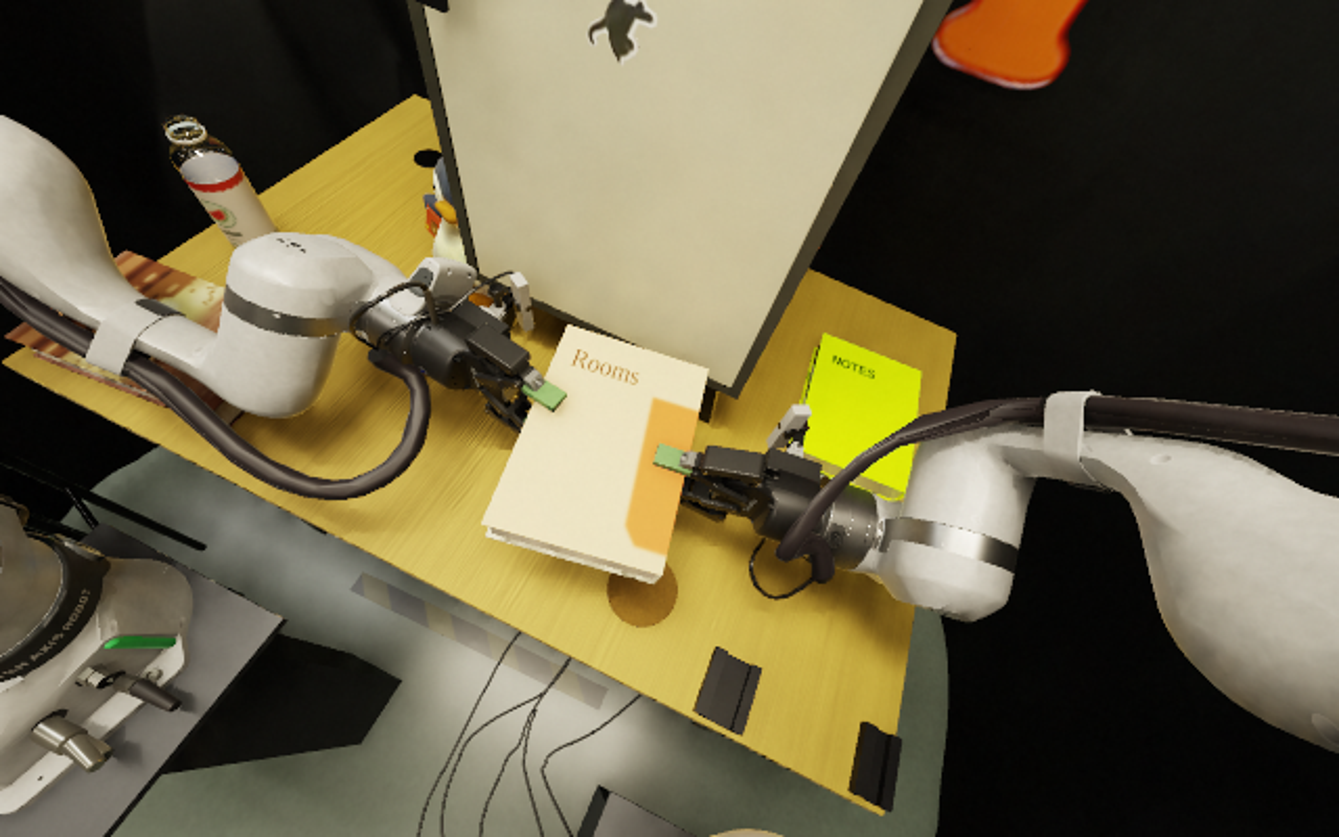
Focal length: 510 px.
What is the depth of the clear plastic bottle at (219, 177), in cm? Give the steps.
Real span ≈ 6.7 cm
Endpoints: (194, 194), (238, 165)
Span in pixels = √((238 - 194)² + (194 - 165)²) = 53 px
Depth = focal length × real span / span in pixels = 510 × 6.7 / 53 = 64.5 cm
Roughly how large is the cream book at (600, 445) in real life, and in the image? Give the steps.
Real span ≈ 24.0 cm
Endpoints: (568, 560), (629, 344)
Span in pixels = √((629 - 568)² + (560 - 344)²) = 224 px
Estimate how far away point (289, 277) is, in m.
0.451
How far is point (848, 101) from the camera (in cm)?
34.9
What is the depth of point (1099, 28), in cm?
61.5
